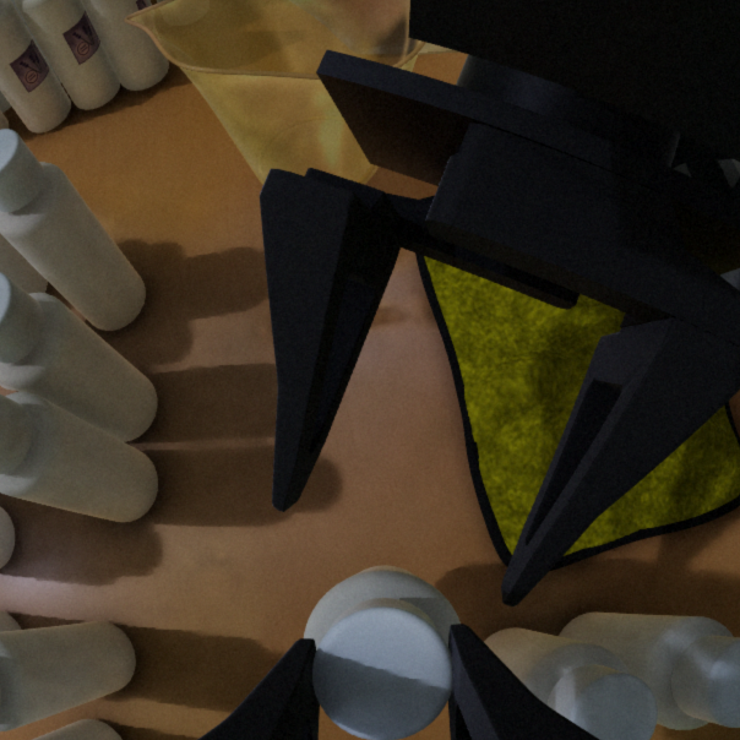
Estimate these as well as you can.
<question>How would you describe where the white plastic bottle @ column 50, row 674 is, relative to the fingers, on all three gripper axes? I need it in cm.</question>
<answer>left: 11.9 cm; down: 7.8 cm; forward: 5.7 cm</answer>
